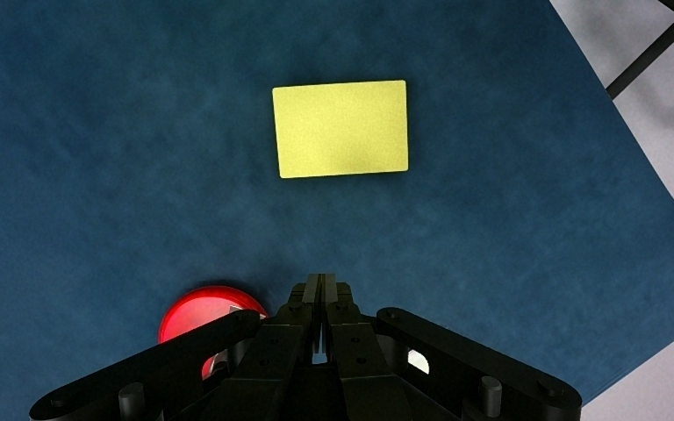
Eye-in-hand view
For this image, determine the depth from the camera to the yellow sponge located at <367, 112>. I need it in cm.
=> I'd estimate 22.3 cm.
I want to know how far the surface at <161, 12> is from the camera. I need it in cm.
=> Roughly 23.6 cm from the viewpoint.
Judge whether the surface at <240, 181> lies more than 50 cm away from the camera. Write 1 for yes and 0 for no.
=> 0
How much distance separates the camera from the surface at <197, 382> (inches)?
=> I'd estimate 3.5 in.
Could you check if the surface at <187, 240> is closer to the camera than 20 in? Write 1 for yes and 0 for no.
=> 1
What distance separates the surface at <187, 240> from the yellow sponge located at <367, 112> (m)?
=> Looks like 0.182 m.
